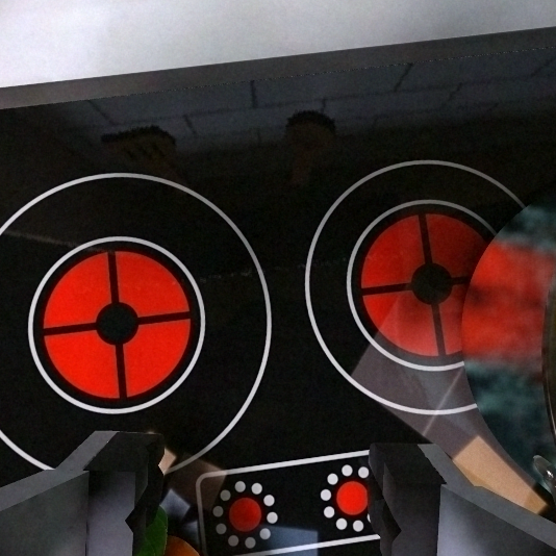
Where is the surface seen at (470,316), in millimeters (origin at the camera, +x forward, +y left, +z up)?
(113, -61, -12)

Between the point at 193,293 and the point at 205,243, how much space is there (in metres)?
0.02

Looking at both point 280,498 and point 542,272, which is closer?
point 542,272

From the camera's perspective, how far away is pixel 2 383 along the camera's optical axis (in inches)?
4.91

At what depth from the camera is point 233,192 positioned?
0.418 ft

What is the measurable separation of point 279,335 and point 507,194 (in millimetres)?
98

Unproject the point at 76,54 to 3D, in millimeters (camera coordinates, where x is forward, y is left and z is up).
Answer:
(131, 76, 85)

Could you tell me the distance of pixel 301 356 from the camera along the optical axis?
0.13 m

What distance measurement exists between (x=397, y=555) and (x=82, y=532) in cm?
5.6

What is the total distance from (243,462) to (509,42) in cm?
18.2

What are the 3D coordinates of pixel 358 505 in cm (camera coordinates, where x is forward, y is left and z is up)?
(12.5, -2.8, -7.7)

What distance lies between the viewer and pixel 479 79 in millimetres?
130

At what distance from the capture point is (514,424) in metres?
0.10

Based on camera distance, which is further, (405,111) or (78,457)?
(405,111)

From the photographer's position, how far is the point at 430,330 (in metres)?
0.13

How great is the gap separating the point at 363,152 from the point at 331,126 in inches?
0.60

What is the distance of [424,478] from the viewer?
0.223 feet

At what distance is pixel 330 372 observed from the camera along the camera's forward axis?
0.13 m

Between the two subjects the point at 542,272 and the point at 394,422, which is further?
the point at 394,422

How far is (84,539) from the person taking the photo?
6.6 cm

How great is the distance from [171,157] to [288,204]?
0.05 m
